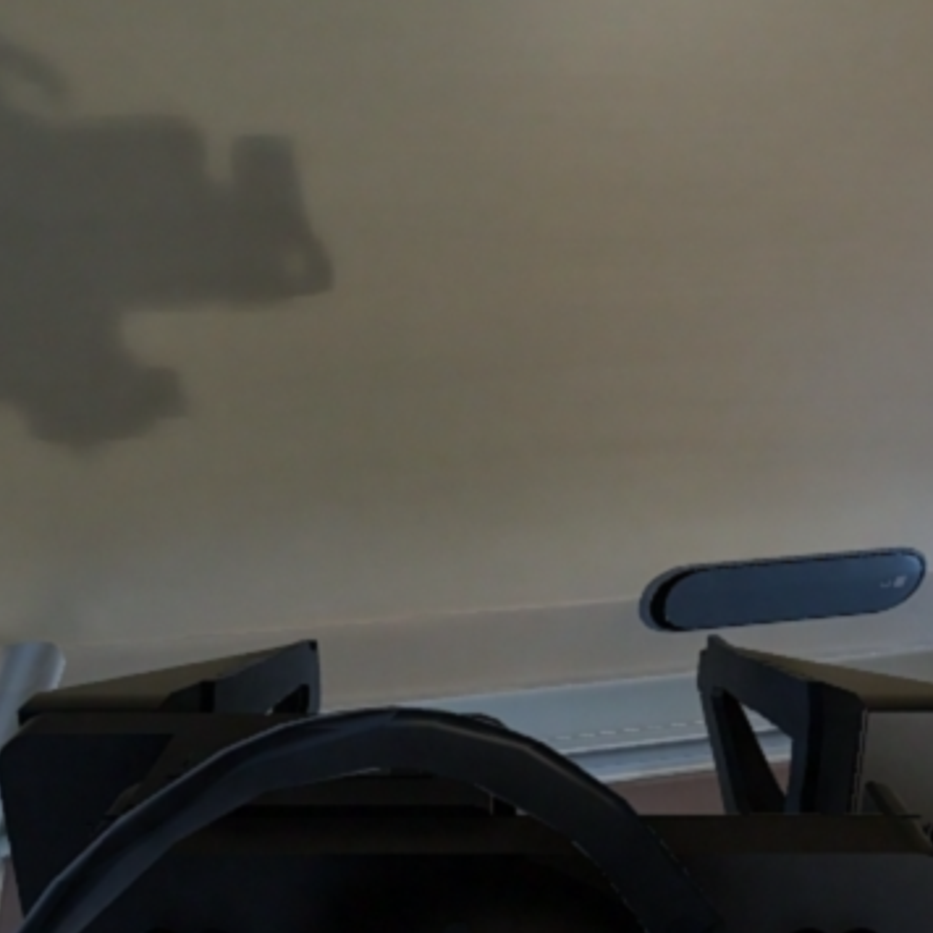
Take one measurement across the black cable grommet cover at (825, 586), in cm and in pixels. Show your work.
True size ≈ 19.2 cm
Endpoints: (663, 601), (919, 578)
Apparent size = √((919 − 663)² + (601 − 578)²) = 257 px
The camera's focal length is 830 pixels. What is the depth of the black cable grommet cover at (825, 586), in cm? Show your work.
Depth = focal length × true size ÷ apparent size = 830 × 19.2 ÷ 257 = 62.0 cm
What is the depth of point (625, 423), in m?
0.48
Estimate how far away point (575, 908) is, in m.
0.09
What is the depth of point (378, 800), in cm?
9.9
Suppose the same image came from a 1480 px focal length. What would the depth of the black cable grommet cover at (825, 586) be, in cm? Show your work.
Depth = focal length × true size ÷ apparent size = 1480 × 19.2 ÷ 257 = 110.6 cm
